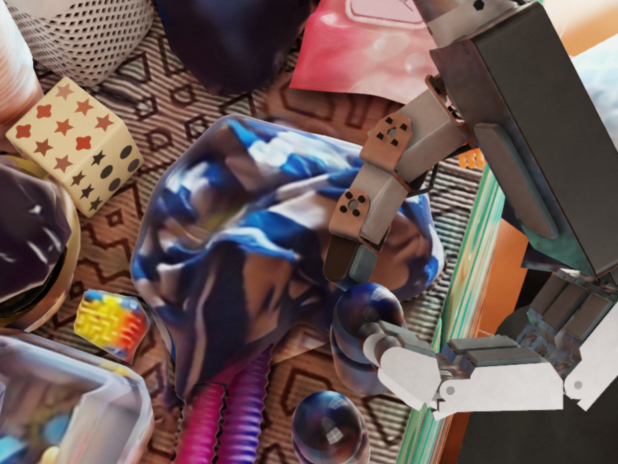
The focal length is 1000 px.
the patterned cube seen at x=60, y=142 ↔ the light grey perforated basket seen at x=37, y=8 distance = 0.085 meters
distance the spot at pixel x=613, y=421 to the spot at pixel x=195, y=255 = 0.892 meters
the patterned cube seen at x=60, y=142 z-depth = 0.645 meters
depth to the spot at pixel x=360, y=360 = 0.555 meters
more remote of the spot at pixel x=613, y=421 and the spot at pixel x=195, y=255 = the spot at pixel x=613, y=421
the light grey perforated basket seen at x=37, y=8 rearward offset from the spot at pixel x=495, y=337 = 0.128 meters
